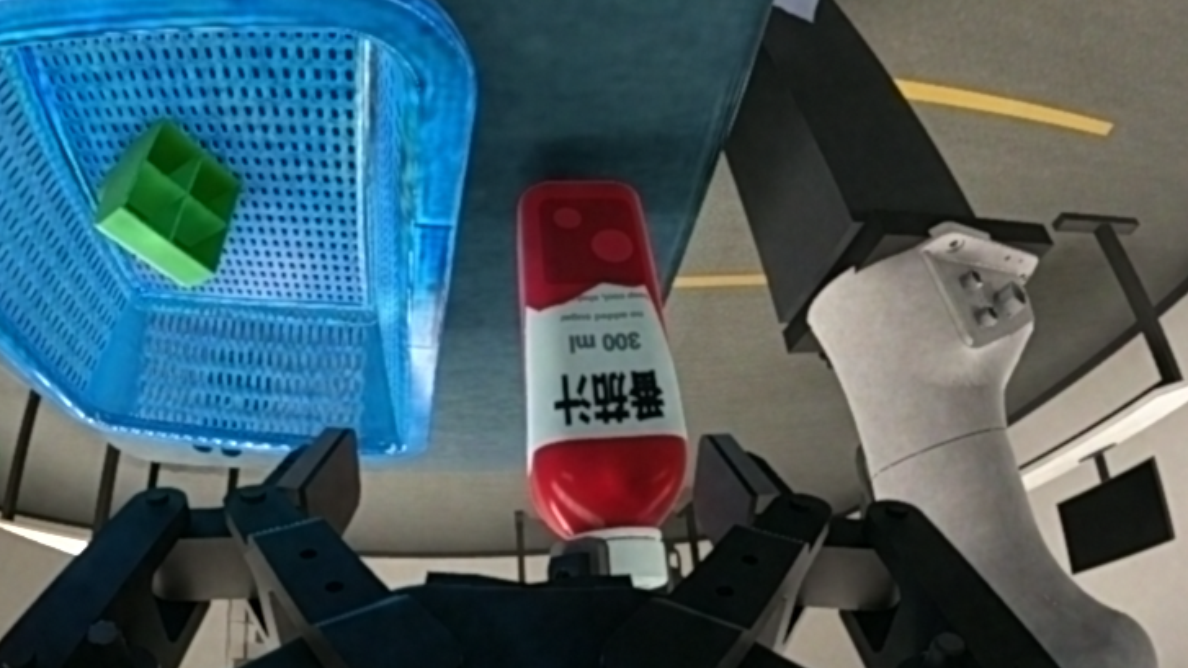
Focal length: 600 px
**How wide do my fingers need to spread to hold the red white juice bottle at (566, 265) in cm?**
6.1 cm

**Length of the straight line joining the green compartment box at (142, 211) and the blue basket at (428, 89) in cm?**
21.7 cm

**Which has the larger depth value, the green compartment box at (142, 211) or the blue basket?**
the green compartment box

